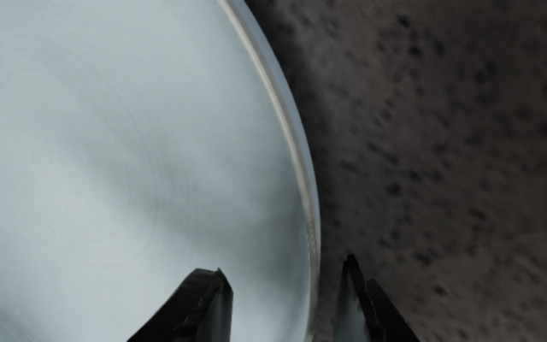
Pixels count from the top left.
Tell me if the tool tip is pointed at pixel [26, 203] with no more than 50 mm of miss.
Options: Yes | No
No
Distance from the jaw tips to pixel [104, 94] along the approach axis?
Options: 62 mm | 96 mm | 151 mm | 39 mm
39 mm
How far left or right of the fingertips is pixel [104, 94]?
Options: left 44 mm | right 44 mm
left 44 mm
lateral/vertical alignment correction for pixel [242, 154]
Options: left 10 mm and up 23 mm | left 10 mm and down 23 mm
left 10 mm and up 23 mm
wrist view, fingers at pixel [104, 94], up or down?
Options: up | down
up
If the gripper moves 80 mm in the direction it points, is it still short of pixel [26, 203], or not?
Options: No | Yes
No
